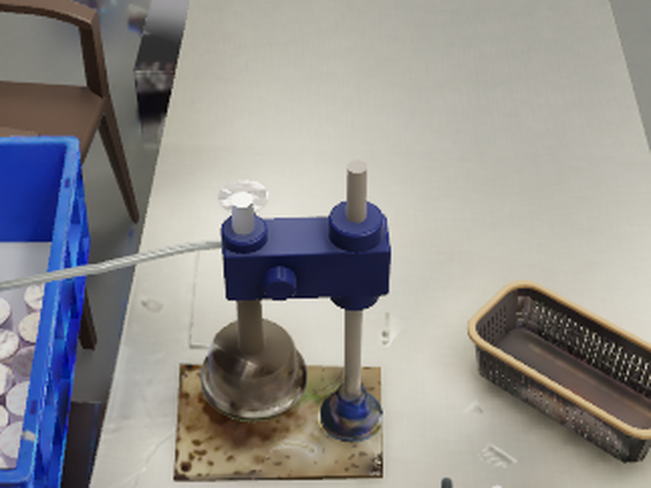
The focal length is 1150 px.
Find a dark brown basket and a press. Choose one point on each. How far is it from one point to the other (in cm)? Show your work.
Dark brown basket: pixel (557, 370), depth: about 152.0 cm
Press: pixel (323, 430), depth: about 146.1 cm
Gap in the image plane: about 32.0 cm
Depth gap = 152.0 - 146.1 = 5.9 cm
Total distance = sqrt(gap in the image plane^2 + depth gap^2) = sqrt(32.0^2 + 5.9^2) = 32.5 cm
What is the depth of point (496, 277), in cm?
165.6
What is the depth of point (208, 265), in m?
1.697
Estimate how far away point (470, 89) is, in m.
1.985
